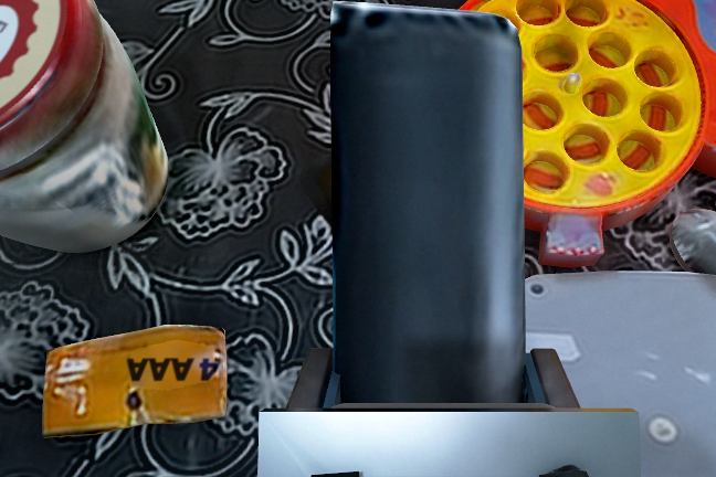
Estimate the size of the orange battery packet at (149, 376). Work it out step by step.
Actual span ≈ 8.4 cm
Edges: (43, 390), (226, 367)
Span in the image = √((226 − 43)² + (390 − 367)²) = 184 px
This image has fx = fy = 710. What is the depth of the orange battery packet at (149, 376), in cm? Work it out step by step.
Depth = focal length × actual span ÷ span in the image = 710 × 8.4 ÷ 184 = 32.4 cm
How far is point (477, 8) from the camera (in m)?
0.386
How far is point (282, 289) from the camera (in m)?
0.354
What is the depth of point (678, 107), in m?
0.365
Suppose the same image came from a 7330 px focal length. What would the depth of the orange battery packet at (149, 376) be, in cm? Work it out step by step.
Depth = focal length × actual span ÷ span in the image = 7330 × 8.4 ÷ 184 = 334.6 cm
